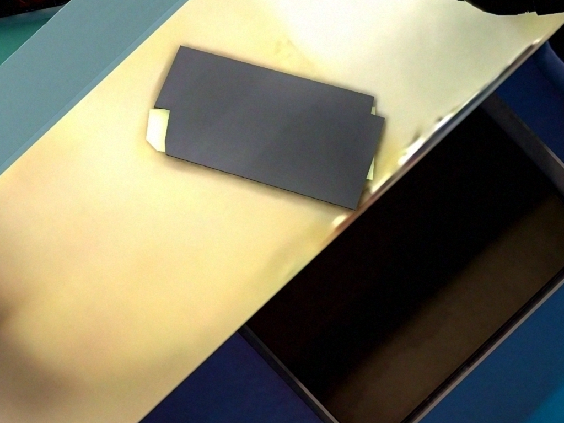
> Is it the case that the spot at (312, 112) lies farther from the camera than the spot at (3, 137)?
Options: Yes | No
Yes
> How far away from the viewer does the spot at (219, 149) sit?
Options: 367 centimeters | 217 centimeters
367 centimeters
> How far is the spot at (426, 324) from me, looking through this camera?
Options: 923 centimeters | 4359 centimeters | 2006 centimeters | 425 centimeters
425 centimeters
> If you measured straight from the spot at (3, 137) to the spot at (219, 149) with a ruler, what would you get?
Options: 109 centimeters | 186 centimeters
109 centimeters
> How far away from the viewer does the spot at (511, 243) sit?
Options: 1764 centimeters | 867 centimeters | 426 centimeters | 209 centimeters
426 centimeters
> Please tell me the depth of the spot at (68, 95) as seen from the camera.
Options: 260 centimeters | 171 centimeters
260 centimeters
